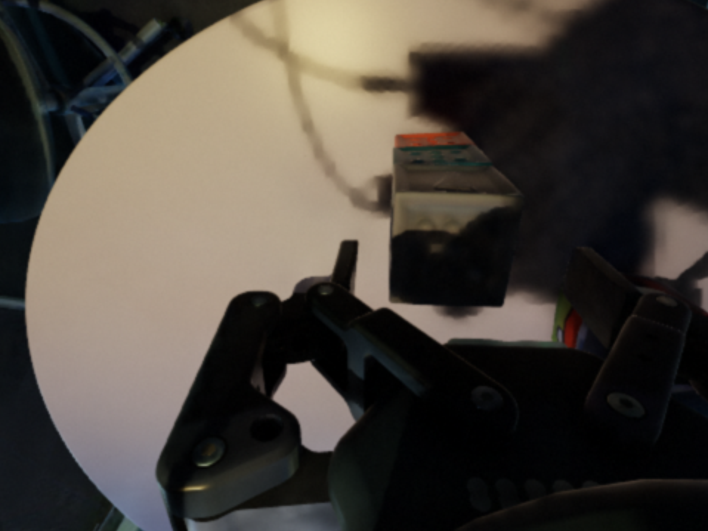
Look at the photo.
Prompt: If we only count the gripper's forward direction, how far is the orange block at (x=455, y=139) from the fingertips?
Response: Approx. 0.137 metres

Prompt: Find which of the point at (x=589, y=95) and the teal block at (x=401, y=157) is closer to the robot's fingertips.
Response: The teal block at (x=401, y=157)

Prompt: Is the point at (x=361, y=175) to your left, gripper-wise? True or false?
Response: True

